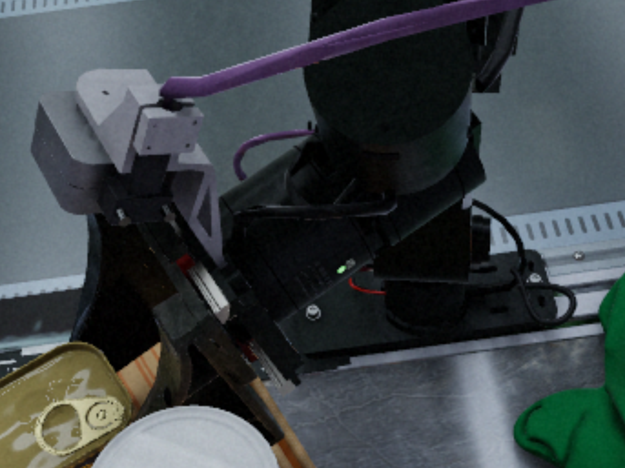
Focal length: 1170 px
Of the spot at pixel (434,417) and the spot at pixel (112,168), the shallower in depth is the spot at pixel (112,168).
The depth of the spot at pixel (622,379) is 32.4 inches.
From the viewpoint of this photo, the spot at pixel (421,101) is 15.2 inches away.
Between the spot at pixel (480,392) and the spot at pixel (203,459), the one closer to the camera is the spot at pixel (203,459).
